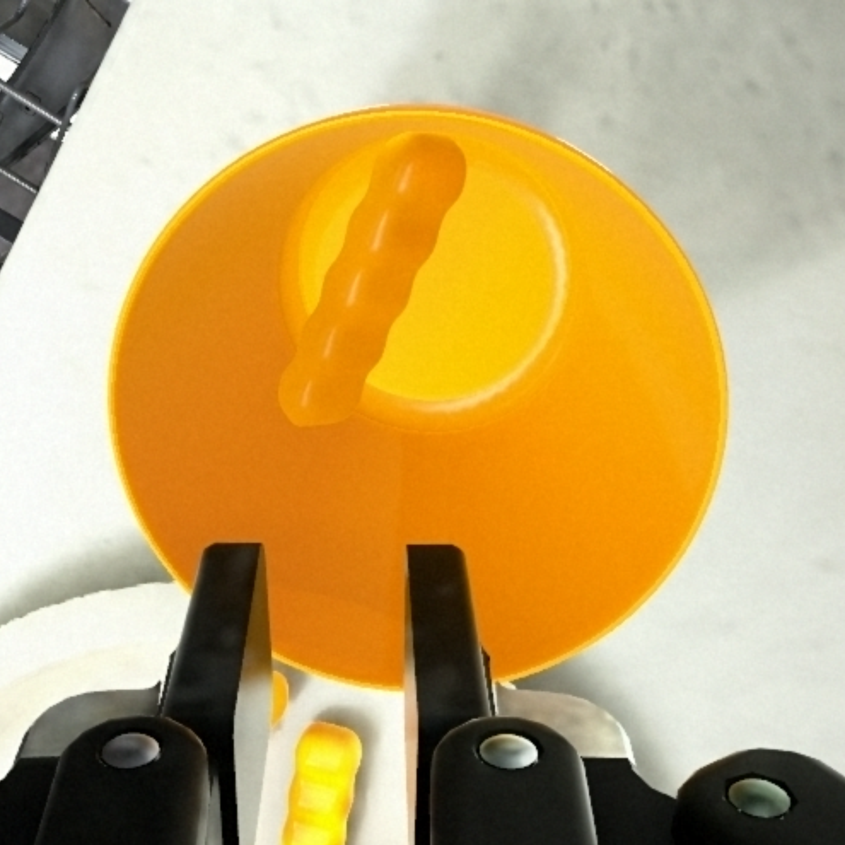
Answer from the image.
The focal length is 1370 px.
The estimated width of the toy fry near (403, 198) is 1.3 centimeters.
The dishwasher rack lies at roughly 55.4 centimeters from the camera.
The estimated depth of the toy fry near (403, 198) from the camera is 19.3 centimeters.
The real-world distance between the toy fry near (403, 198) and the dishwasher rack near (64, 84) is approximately 40.2 centimeters.
